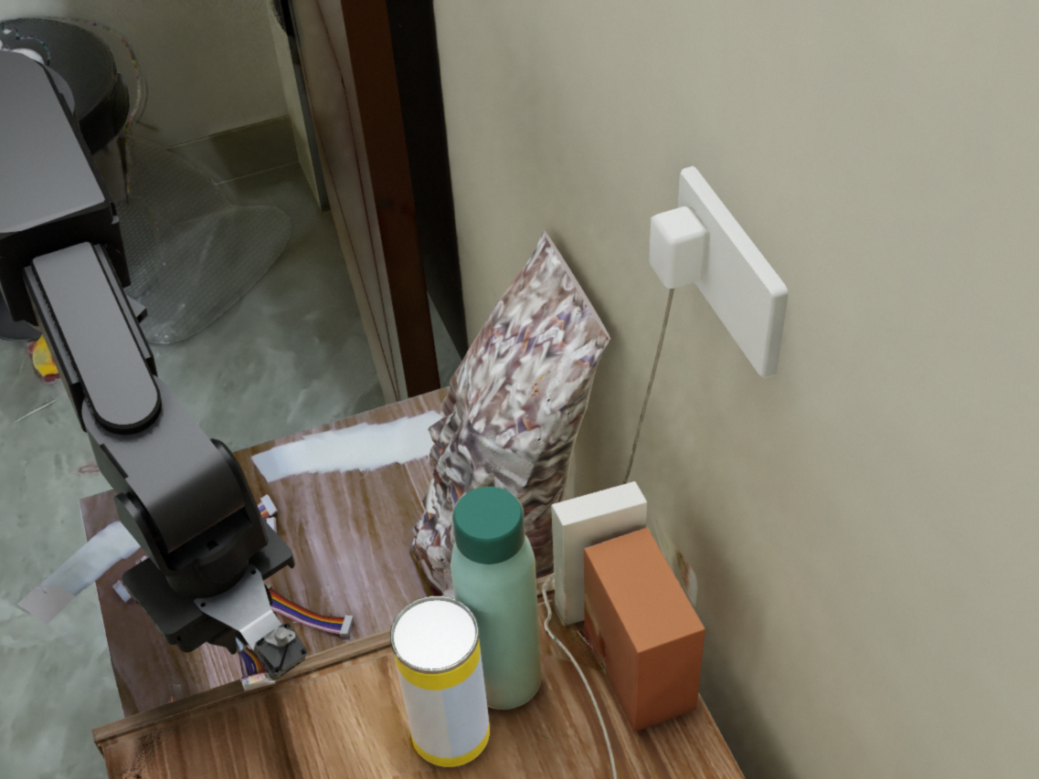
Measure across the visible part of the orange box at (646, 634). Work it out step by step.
Actual span ~ 14.2 cm
Edges: (601, 542), (685, 713)
Apparent span = sqrt((685 - 601)**2 + (713 - 542)**2) = 191 px
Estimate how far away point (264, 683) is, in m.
0.982
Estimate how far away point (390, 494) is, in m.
1.396
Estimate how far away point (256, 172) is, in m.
2.778
